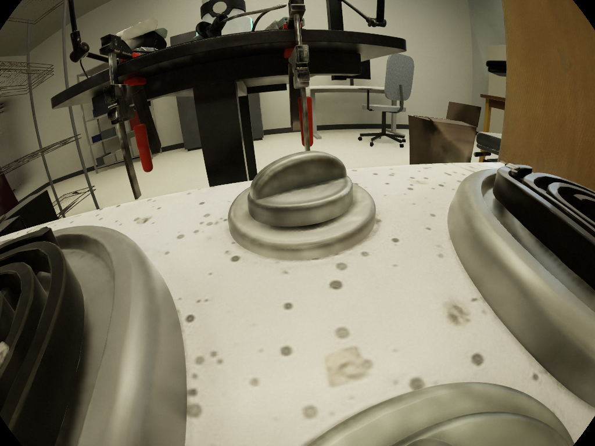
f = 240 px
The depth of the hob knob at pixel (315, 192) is 7.5 centimetres.
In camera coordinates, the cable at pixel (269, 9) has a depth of 22.5 centimetres.
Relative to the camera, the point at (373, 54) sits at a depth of 35.0 centimetres.
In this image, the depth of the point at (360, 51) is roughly 33.7 centimetres.
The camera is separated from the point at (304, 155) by 7.7 centimetres.
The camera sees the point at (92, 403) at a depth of 1.9 centimetres.
